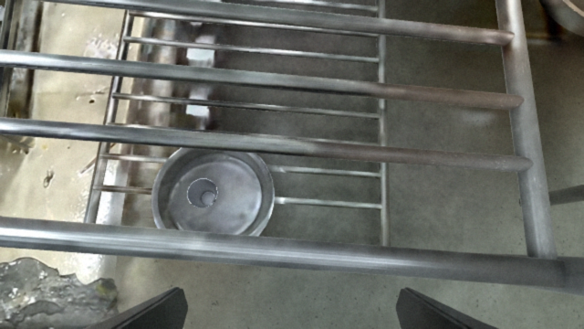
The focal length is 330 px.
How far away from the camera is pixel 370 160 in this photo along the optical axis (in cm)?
34.4

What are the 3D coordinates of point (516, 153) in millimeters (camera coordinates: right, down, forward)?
(245, -11, 366)

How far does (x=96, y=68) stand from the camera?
13.53 inches

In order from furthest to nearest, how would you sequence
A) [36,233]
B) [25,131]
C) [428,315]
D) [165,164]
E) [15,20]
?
[15,20], [165,164], [25,131], [36,233], [428,315]

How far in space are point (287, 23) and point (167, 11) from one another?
5.27 inches

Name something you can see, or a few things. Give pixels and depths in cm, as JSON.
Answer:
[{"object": "steel drying rack", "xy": [174, 245], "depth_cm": 29.3}, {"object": "small steel cup", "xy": [198, 193], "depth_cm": 74.4}]

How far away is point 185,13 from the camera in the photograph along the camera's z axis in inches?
14.62

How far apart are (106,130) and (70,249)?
0.113 m

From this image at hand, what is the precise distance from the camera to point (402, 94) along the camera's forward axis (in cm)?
36.0

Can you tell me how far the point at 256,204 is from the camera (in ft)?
2.535

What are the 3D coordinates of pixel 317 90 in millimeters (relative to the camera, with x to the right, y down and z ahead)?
(27, -79, 358)

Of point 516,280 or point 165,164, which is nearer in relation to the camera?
point 516,280

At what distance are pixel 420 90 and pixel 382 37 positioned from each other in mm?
604

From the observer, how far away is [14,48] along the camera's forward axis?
0.836 metres

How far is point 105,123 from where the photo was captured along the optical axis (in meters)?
0.809

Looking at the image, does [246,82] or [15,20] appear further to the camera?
[15,20]

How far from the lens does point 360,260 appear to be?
30.0 cm
